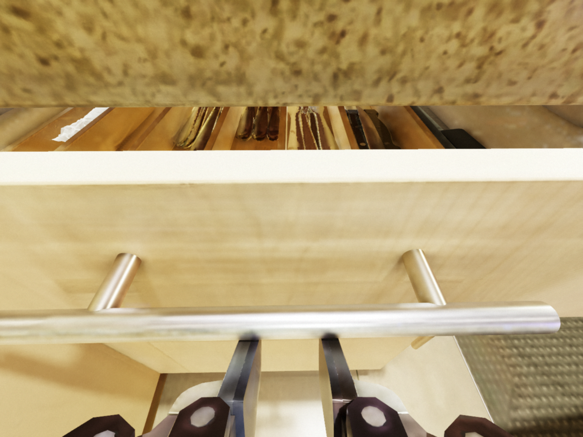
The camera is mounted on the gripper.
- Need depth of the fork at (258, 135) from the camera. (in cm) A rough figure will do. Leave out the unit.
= 26
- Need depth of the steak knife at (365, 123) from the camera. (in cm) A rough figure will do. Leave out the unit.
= 28
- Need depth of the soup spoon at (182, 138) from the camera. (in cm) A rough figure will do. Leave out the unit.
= 25
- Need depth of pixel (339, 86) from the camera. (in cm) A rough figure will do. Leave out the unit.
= 9
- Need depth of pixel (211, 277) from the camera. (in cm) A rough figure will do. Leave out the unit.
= 12
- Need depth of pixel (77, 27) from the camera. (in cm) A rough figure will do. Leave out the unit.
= 8
